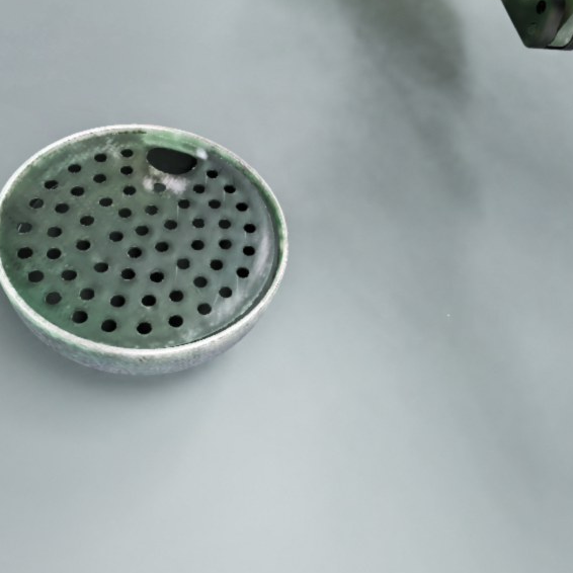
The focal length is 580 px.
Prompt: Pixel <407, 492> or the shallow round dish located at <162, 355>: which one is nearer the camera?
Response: the shallow round dish located at <162, 355>

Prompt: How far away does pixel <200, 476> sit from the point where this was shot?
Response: 181 mm

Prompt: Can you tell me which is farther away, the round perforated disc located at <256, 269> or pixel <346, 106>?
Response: pixel <346, 106>

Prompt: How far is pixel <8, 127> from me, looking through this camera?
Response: 236 mm

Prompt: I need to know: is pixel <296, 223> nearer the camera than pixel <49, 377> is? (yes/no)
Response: no

